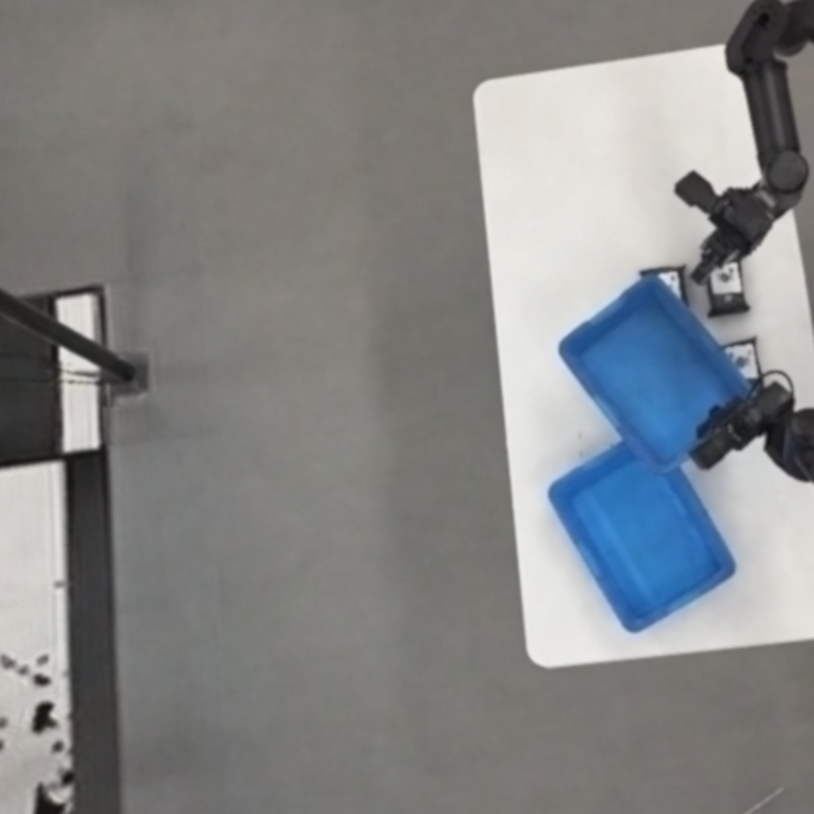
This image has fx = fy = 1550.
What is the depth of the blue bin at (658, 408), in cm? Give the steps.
True size ≈ 24.2 cm
Opposite edges: (604, 415), (708, 332)
Size in the image = √((708 - 604)² + (415 - 332)²) = 133 px
Depth = focal length · true size / size in the image = 1550 · 24.2 / 133 = 282.0 cm
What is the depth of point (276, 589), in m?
3.778
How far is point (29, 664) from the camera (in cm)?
381.8
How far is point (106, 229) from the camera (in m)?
4.088
